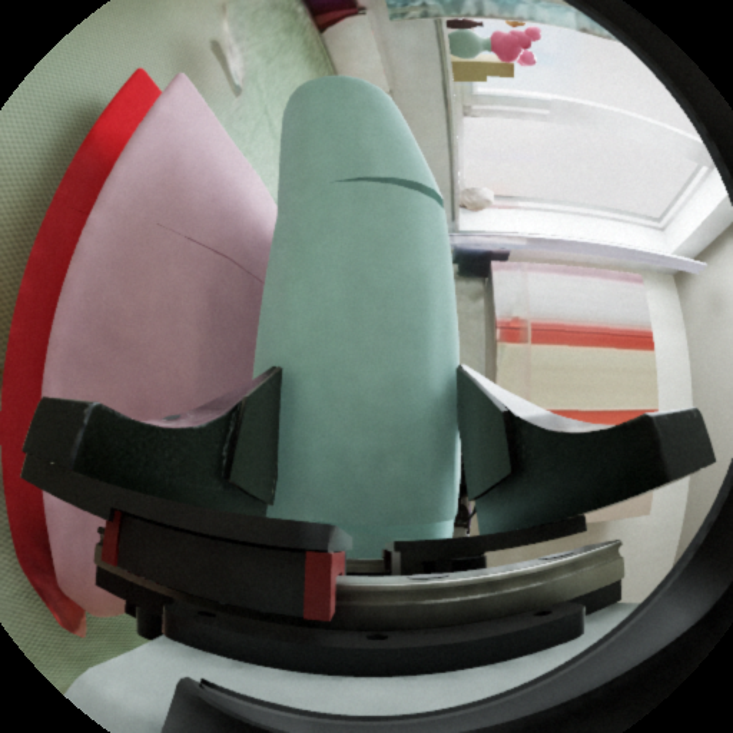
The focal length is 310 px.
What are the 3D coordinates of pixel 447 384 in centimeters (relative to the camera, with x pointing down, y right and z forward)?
(0.8, 3.7, 13.6)

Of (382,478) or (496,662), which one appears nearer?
(496,662)

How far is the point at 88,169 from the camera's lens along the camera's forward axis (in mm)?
142

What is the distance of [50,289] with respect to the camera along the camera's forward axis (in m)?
0.134

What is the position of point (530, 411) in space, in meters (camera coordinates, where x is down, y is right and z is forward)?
(0.014, 0.051, 0.086)

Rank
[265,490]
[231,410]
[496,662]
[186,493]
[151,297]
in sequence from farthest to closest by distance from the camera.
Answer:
[151,297] > [265,490] > [231,410] > [186,493] > [496,662]

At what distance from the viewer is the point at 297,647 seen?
2.1cm

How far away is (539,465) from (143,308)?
0.228 meters

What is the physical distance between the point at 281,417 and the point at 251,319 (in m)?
0.173

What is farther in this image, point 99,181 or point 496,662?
point 99,181

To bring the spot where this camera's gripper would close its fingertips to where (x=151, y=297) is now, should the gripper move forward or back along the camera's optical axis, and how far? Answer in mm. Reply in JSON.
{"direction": "forward", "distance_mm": 28}

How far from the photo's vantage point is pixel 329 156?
0.491ft

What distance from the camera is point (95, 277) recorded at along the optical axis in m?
0.135

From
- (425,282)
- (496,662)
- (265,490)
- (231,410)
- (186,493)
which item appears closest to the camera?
(496,662)

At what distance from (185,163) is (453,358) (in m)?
0.251

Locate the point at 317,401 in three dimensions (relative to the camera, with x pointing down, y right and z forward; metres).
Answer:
(0.015, -0.021, 0.127)

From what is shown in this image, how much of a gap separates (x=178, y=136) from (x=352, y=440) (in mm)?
266

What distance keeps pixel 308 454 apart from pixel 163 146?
248 millimetres

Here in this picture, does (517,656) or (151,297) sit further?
(151,297)

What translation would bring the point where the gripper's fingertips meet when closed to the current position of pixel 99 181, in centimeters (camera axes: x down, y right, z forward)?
(-15.3, -22.6, 1.1)

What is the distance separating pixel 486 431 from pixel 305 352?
81 mm

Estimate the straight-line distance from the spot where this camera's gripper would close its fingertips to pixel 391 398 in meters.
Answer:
0.024

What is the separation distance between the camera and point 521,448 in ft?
0.263

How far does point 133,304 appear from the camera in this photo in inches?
6.34

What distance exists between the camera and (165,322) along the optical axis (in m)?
0.182

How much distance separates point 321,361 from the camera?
0.426 ft

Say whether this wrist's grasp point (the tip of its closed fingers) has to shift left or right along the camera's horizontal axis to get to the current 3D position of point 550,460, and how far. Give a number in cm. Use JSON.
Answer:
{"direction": "right", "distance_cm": 4.3}
